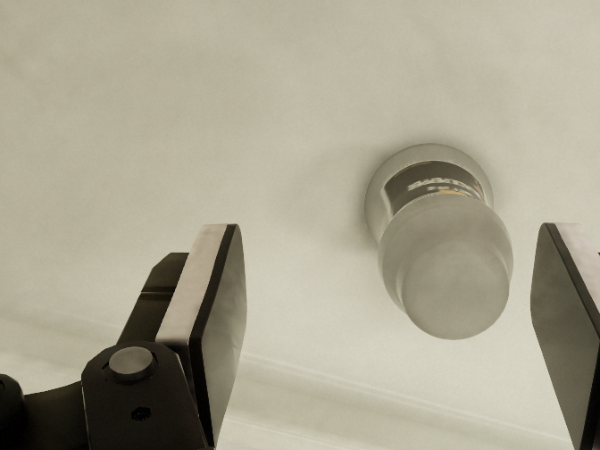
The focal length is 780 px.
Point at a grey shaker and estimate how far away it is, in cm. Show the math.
Position in the image: (435, 188)
Edges: (377, 265), (500, 219)
Size in the image = sqrt((500 - 377)^2 + (265 - 219)^2) = 131 px
True size ≈ 3.6 cm
Distance = focal length * true size / size in the image = 780 * 3.6 / 131 = 21.4 cm
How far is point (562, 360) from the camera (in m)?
0.124
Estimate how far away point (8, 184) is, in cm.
26.0
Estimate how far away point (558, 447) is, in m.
0.302
